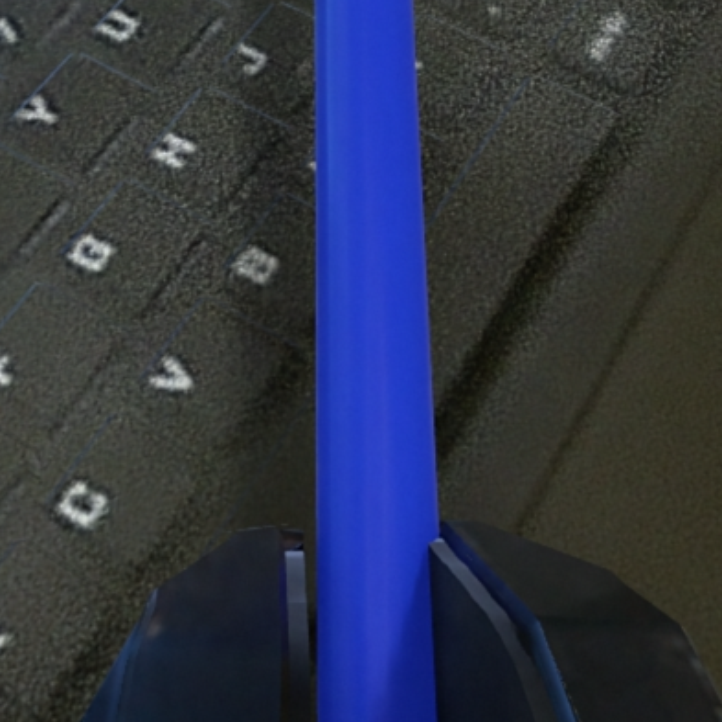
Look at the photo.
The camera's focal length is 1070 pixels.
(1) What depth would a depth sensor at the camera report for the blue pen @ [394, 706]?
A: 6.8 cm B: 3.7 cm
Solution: A: 6.8 cm
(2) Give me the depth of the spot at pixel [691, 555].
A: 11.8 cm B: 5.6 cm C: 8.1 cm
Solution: A: 11.8 cm
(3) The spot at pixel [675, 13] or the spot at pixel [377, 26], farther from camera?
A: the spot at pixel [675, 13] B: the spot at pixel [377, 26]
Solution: A: the spot at pixel [675, 13]
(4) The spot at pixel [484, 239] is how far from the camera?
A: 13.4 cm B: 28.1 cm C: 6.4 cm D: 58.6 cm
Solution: A: 13.4 cm
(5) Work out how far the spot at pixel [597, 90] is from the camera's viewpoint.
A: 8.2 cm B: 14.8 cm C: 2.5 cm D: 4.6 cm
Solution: B: 14.8 cm
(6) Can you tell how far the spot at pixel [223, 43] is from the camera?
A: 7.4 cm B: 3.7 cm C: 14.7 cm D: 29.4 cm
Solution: C: 14.7 cm
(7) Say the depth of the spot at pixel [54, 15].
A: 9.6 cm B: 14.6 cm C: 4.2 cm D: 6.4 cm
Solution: B: 14.6 cm
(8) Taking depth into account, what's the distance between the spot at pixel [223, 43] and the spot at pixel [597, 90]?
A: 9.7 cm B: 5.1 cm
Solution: B: 5.1 cm
